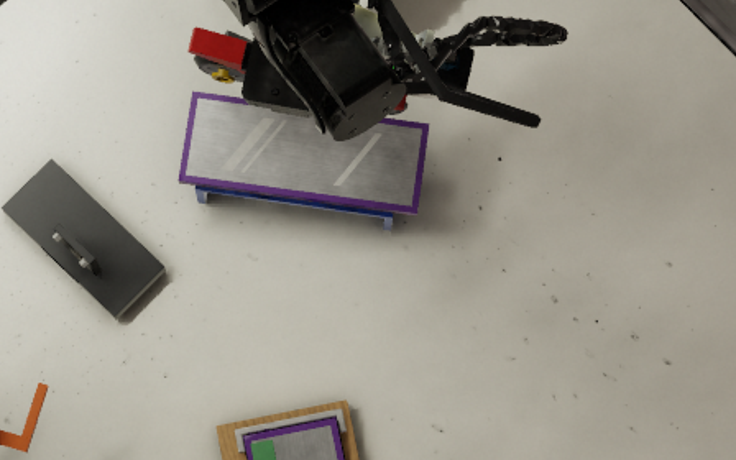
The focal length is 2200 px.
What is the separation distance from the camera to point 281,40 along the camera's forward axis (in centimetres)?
135.3

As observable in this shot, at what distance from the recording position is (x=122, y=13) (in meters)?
1.723

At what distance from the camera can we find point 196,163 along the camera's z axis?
1.641m

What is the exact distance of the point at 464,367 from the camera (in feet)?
5.474

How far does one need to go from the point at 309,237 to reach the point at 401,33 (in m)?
0.363

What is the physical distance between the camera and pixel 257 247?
66.34 inches

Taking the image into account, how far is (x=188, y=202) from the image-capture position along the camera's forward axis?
1691 mm

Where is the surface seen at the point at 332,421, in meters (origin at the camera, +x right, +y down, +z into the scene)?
(-0.026, 0.142, 1.634)

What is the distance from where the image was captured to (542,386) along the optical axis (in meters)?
1.667

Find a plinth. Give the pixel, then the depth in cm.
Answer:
(71, 229), 167.0 cm

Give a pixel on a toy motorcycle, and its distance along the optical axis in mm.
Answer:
[220, 51], 1555 mm

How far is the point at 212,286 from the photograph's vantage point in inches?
66.05

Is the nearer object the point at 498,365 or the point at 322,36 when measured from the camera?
the point at 322,36

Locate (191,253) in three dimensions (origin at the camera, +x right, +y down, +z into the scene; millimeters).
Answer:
(-135, 18, 1683)

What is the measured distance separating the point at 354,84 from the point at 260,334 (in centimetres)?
37.7

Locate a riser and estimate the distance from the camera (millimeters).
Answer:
[202, 193], 1656 millimeters

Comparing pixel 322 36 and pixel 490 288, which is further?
pixel 490 288

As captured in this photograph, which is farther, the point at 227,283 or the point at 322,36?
the point at 227,283

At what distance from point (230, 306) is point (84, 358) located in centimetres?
11.7

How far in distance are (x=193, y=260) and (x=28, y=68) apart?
0.200 meters
